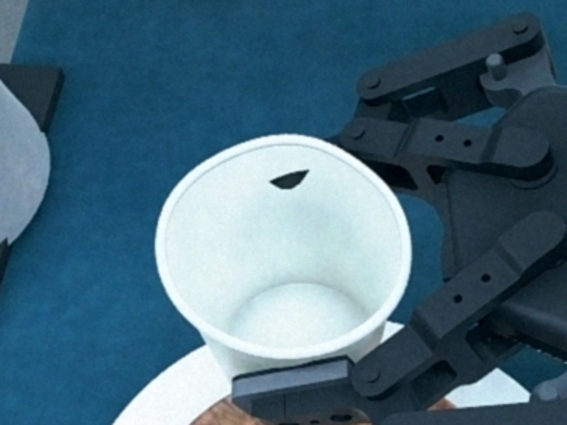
3D distance between the white paper cup at (x=217, y=271) and the surface at (x=548, y=209) (cm): 11.5
estimated 3D distance, the surface at (x=402, y=404) to the surface at (x=196, y=141) (cm): 32.1
range to the white paper cup at (x=217, y=271) (cm): 31.2
camera range to the surface at (x=381, y=283) (cm): 30.3
the surface at (x=402, y=404) camera depth (cm): 24.3
